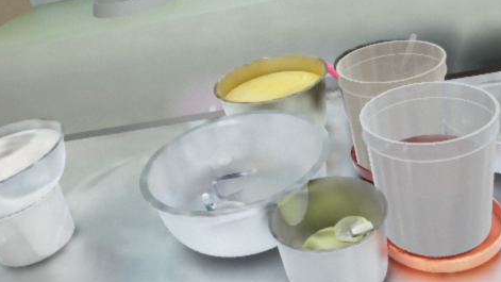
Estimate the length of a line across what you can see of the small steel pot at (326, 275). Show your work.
Physical size ~ 11.6 cm
Edge pixels: (275, 240), (386, 240)
Size in pixels = 386 - 275 = 111 px
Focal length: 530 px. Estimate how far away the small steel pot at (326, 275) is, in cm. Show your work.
Distance = focal length * physical size / size in pixels = 530 * 11.6 / 111 = 55.4 cm
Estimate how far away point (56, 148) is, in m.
0.699
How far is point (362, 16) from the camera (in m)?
2.050
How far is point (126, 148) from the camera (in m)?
0.992
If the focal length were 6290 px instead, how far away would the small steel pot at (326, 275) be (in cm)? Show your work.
Distance = focal length * physical size / size in pixels = 6290 * 11.6 / 111 = 657.3 cm
